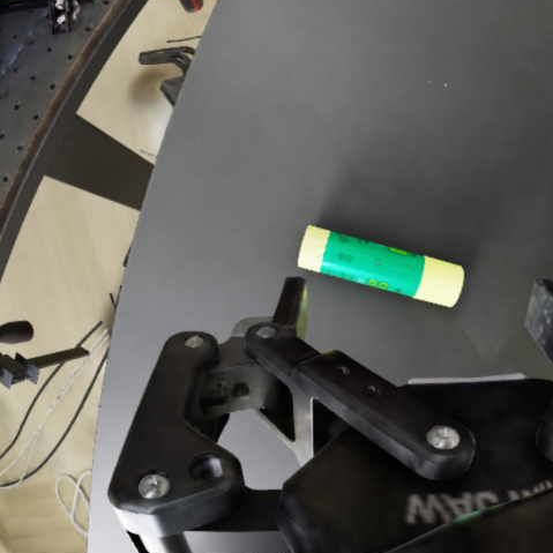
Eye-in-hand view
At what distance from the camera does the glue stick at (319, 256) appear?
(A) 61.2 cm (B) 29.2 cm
B
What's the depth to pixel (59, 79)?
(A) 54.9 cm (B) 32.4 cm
B
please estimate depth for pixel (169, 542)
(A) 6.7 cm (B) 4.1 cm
A
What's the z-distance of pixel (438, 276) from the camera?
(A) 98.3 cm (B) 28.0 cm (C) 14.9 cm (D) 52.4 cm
B
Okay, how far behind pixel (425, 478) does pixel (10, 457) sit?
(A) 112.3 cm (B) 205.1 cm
A
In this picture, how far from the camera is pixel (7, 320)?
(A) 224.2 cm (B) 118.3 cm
B
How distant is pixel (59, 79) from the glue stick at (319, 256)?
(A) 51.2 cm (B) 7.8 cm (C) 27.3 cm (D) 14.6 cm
C
